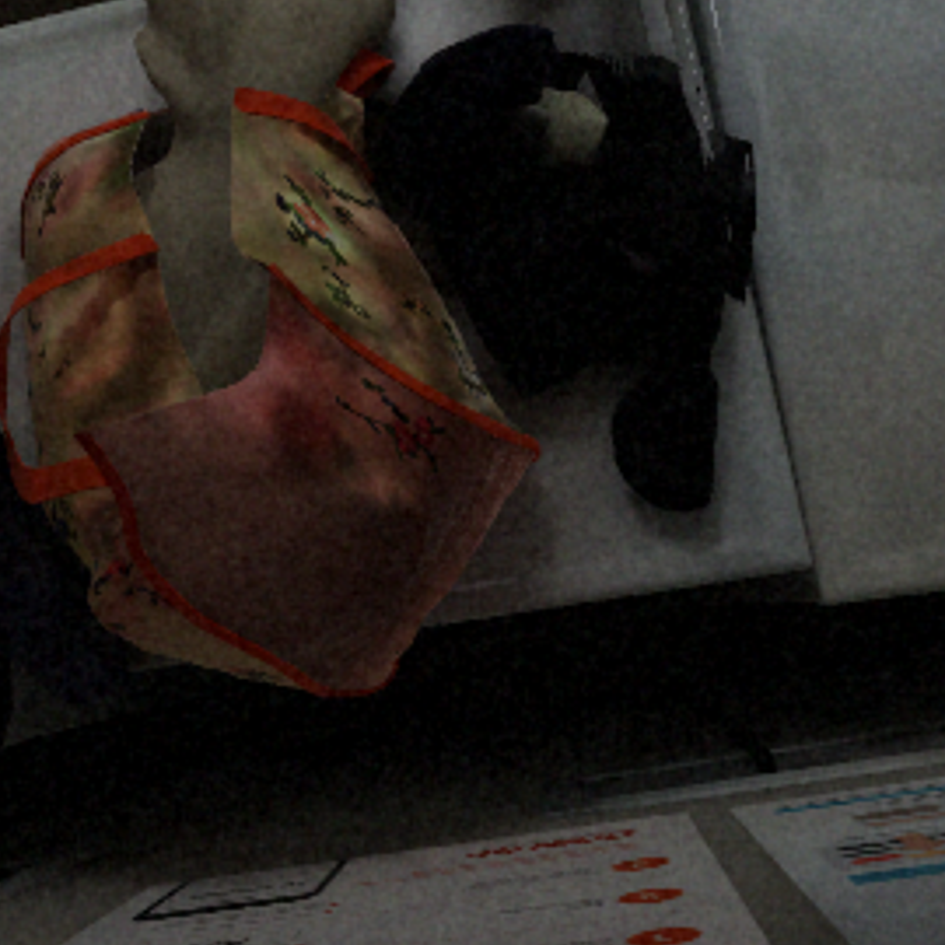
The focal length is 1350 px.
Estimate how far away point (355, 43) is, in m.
1.083
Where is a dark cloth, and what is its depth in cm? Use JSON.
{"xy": [547, 309], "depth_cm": 105.3}
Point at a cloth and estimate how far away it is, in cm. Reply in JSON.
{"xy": [530, 159], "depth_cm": 107.1}
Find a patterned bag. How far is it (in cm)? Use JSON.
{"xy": [218, 554], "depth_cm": 85.3}
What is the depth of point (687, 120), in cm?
116.0
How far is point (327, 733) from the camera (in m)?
2.293
